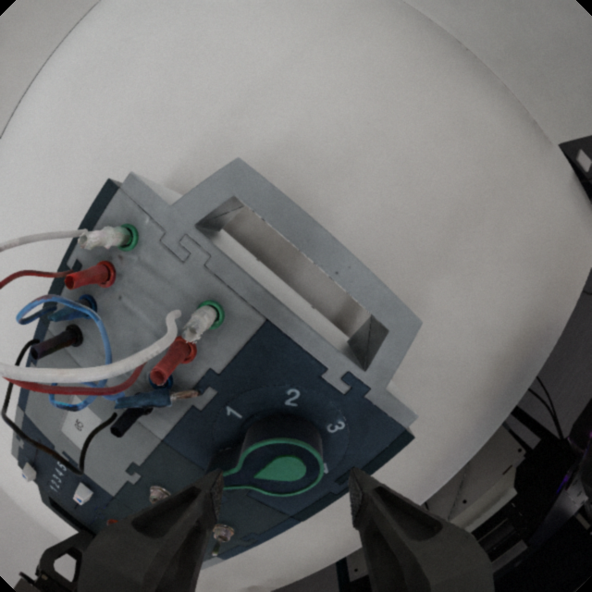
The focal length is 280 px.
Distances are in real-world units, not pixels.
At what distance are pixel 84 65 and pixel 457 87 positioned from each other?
1.257ft

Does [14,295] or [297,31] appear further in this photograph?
[14,295]

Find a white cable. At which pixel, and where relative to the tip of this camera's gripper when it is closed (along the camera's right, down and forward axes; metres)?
(71, 378), offset (-0.042, -0.069, -0.059)

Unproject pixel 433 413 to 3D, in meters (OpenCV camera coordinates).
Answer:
(0.133, 0.114, 0.233)

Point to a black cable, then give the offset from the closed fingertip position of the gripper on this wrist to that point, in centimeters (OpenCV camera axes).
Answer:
(81, 464), offset (-8.5, -1.6, -2.5)

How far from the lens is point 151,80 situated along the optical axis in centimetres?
17.6

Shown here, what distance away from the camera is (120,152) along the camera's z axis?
0.188 meters

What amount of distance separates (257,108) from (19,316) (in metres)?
0.209

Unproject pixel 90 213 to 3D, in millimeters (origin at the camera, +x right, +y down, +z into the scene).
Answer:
(-108, -43, 115)

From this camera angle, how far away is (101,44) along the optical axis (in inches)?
6.36

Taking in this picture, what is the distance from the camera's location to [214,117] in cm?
18.6

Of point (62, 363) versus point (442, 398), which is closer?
point (62, 363)

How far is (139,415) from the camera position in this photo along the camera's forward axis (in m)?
0.120

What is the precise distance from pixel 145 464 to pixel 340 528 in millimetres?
265

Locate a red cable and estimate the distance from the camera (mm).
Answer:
(42,387), 50 mm

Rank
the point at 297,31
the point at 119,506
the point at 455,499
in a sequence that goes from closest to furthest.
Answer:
1. the point at 119,506
2. the point at 297,31
3. the point at 455,499

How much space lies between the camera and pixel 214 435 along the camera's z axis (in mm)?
136

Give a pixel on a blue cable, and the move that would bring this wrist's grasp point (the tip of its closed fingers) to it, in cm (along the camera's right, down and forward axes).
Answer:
(73, 304), offset (-9.1, -8.3, -0.9)

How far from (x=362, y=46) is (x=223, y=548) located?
445 mm

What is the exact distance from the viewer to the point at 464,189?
7.82 inches

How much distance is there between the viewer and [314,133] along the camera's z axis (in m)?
0.191
